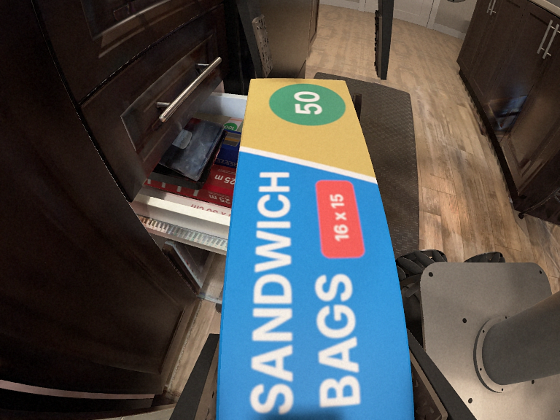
Judging by eye, the surface at column 124, row 21 is 24.4 cm from the camera.
The photo places the surface at column 60, row 272 at a depth of 25.2 cm.
Taking depth into account, the surface at column 446, row 151 and the blue sandwich bag box at column 325, row 251 are 146.6 cm apart.
Checking the surface at column 170, row 377 against the surface at column 446, row 151, the farther from the camera turns out to be the surface at column 446, row 151.
The camera's distance to the surface at column 327, row 243 comes out to 10.3 cm.
The surface at column 1, row 204 and the surface at column 170, row 377 are 71.4 cm apart.
